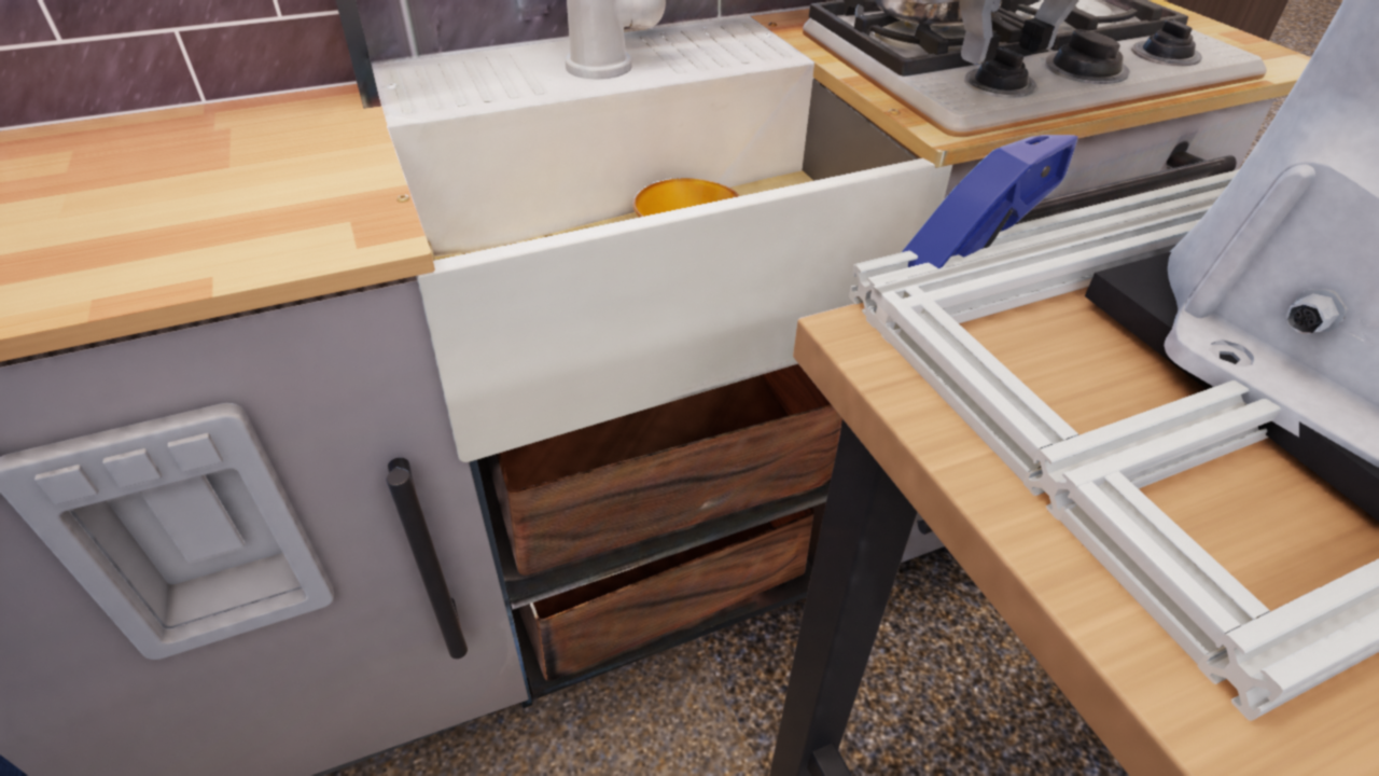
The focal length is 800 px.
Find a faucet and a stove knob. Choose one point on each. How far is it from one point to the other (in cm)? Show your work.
Faucet: pixel (587, 28), depth ≈ 57.2 cm
Stove knob: pixel (1004, 63), depth ≈ 55.4 cm
Gap in the image plane ≈ 29.3 cm
Depth gap = 57.2 - 55.4 = 1.8 cm
Total distance = √(gap in the image plane² + depth gap²) = √(29.3² + 1.8²) = 29.4 cm
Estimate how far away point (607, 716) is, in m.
0.779
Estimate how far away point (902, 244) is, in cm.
55.7
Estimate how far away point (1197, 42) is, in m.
0.634
